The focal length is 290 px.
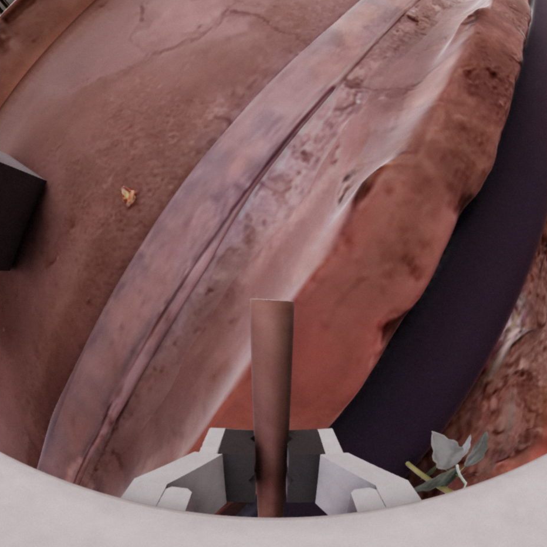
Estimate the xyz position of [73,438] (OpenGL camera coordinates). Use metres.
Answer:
(-0.264, -0.208, -0.262)

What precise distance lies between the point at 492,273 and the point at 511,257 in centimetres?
2.6

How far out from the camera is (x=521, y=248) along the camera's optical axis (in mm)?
164

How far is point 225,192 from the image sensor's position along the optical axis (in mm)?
266

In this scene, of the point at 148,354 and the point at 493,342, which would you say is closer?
the point at 493,342

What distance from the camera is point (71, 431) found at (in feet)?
0.86

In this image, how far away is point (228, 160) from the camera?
0.27 metres

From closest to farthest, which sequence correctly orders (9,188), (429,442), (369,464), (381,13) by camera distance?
(369,464) < (429,442) < (9,188) < (381,13)

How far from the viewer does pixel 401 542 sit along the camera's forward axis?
2.2cm

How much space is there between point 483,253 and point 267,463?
0.631ft

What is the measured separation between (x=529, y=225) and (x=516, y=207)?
0.068 ft

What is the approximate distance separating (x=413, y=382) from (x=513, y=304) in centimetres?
10.7

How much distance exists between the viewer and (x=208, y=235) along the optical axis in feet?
0.88

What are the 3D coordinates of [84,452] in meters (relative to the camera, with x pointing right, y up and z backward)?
(-0.252, -0.229, -0.264)

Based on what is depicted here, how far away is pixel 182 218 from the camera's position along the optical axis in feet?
0.87

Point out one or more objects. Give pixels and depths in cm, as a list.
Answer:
- short brown wooden stick (267, 378): 6.9 cm

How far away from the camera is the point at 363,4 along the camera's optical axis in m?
0.28

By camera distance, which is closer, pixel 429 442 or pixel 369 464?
pixel 369 464
